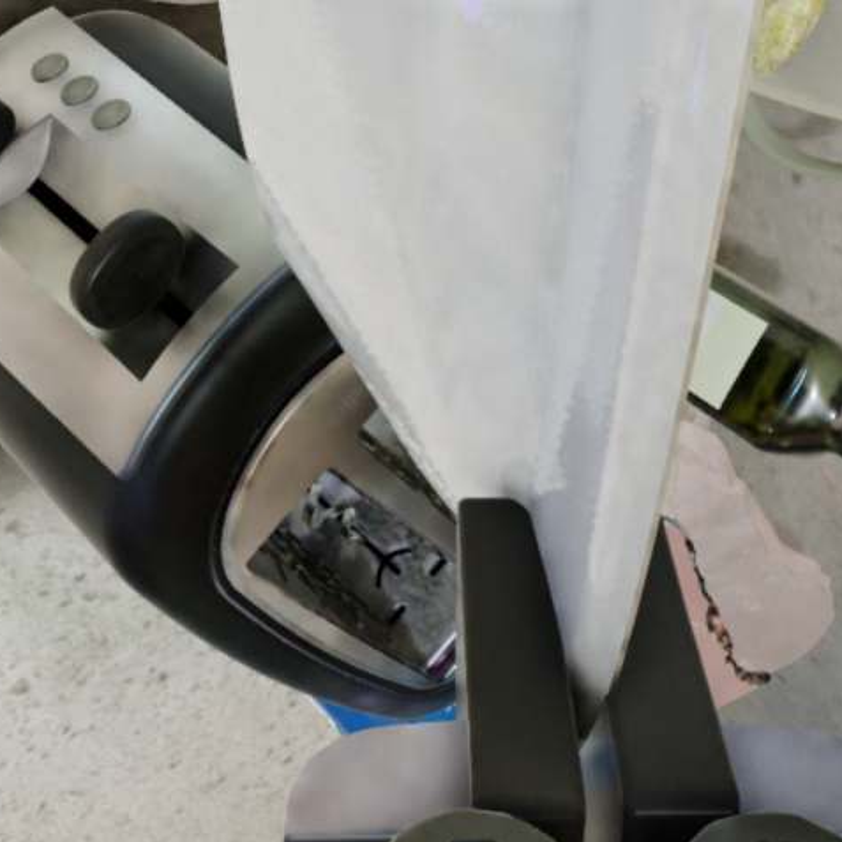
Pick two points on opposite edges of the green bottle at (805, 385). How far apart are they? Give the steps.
Actual span ≈ 5.7 cm
Endpoints: (766, 453), (836, 333)
Span in pixels = √((836 - 766)² + (453 - 333)²) = 139 px
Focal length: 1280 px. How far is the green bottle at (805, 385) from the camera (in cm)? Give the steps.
Depth = focal length · actual span / span in pixels = 1280 · 5.7 / 139 = 52.5 cm
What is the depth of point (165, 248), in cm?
35.7
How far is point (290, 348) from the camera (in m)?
0.351
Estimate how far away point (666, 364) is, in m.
0.062
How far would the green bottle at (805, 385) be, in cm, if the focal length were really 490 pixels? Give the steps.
Depth = focal length · actual span / span in pixels = 490 · 5.7 / 139 = 20.1 cm
